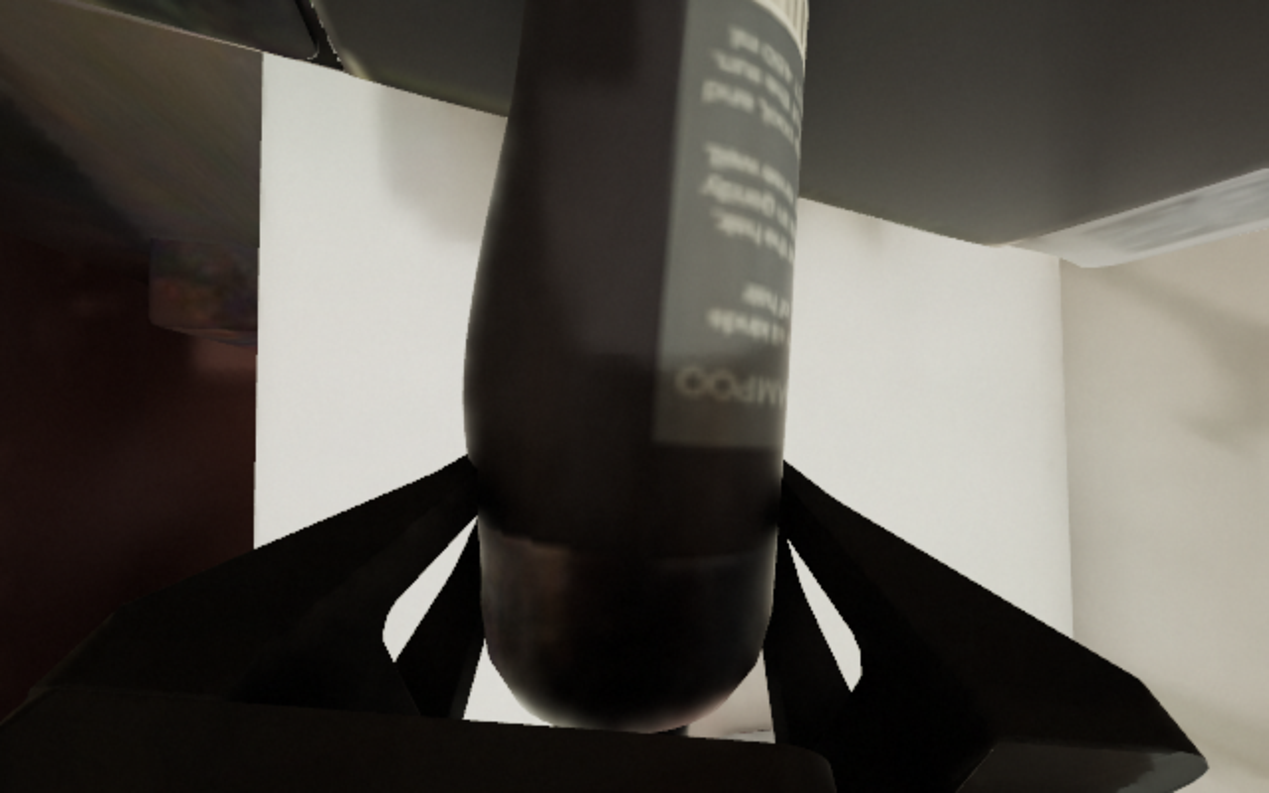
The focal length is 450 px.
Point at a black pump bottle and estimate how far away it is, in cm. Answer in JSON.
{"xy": [641, 339], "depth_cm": 7.2}
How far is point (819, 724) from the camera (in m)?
0.082
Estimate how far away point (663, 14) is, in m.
0.075
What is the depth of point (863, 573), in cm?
5.8
